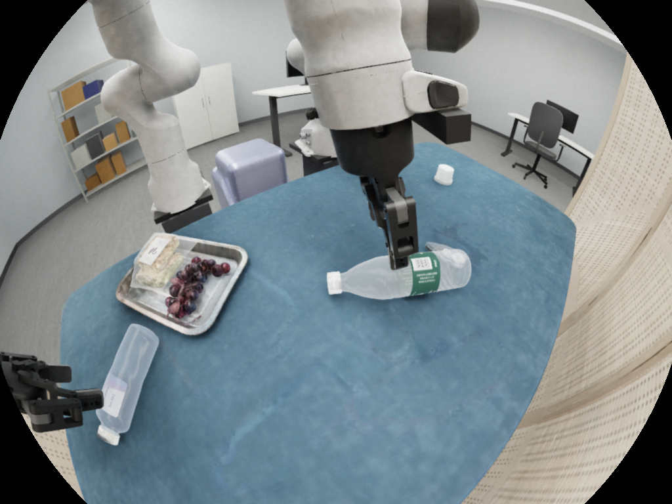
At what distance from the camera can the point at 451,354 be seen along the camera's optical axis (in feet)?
0.97

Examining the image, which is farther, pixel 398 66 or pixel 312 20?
pixel 398 66

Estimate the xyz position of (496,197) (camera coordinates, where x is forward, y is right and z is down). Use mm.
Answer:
(618, 487, -166)

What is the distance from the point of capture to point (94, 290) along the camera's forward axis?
1.132 feet

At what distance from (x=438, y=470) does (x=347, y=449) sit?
0.11m

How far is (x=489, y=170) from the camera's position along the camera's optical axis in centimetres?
76.6

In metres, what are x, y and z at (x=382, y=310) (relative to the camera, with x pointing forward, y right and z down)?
(0.353, 0.069, 0.088)

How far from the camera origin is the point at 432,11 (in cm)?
12.8

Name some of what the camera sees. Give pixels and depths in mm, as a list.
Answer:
- food package [155, 272]: 346 mm
- clear bottle [426, 272]: 331 mm

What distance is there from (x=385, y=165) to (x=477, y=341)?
293 millimetres

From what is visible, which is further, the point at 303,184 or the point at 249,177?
the point at 249,177

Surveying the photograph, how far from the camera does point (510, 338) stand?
30.5cm

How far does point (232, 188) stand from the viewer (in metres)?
0.72

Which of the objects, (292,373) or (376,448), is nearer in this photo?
(376,448)

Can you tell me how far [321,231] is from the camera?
48.1 cm

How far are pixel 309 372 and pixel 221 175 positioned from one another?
0.74 m

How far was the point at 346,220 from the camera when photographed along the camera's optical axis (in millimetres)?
507

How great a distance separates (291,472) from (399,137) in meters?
0.35
